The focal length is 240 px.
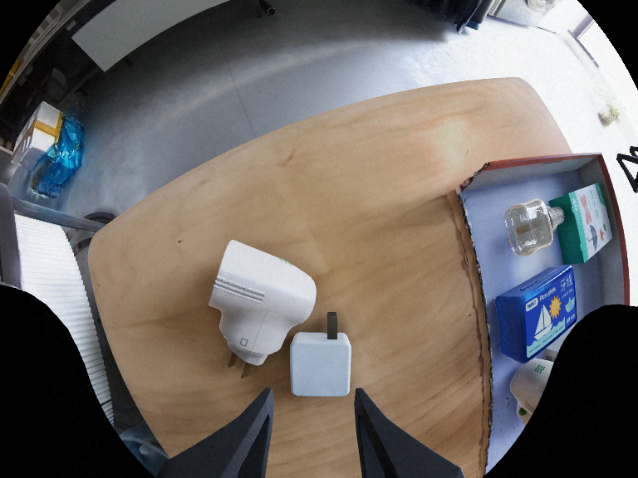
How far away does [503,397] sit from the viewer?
0.461ft

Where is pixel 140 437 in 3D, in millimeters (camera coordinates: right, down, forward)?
(-307, 343, 234)

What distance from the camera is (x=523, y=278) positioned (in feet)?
0.51

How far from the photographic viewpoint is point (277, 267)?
124 mm

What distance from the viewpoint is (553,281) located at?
124 mm

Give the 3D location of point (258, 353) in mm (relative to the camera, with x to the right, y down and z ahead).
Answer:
(-33, 62, 120)

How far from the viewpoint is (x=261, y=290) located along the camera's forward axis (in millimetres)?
112

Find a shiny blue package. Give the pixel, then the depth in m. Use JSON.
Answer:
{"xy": [66, 148], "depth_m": 0.492}

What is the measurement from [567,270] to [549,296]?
3.5 cm

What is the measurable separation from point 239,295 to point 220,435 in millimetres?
64

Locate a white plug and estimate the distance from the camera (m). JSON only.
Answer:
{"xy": [252, 315], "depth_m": 0.115}

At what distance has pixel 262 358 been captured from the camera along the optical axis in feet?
0.42

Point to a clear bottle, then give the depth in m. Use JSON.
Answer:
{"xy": [524, 238], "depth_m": 0.138}

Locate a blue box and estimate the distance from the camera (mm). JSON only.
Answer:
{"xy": [547, 304], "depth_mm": 121}

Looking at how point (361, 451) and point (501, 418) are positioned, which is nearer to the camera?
point (361, 451)

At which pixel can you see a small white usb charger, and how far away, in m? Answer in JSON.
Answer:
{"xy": [326, 363], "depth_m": 0.129}

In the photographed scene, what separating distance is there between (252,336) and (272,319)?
14 millimetres

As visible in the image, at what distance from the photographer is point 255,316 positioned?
0.12 m

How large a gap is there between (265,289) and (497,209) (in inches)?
7.41

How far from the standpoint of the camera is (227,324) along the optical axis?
120 mm

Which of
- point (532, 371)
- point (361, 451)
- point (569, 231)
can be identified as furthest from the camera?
point (569, 231)

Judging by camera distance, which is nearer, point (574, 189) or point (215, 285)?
point (215, 285)
